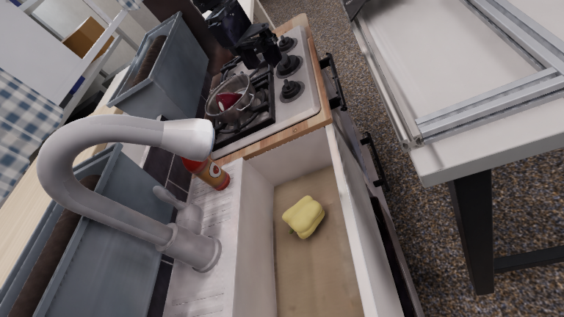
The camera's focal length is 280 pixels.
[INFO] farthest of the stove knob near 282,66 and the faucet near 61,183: stove knob
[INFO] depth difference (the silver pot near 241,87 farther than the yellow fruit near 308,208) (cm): 12
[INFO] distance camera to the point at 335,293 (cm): 38
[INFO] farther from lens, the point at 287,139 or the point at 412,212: point at 412,212
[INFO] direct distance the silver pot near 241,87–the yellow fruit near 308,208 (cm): 27
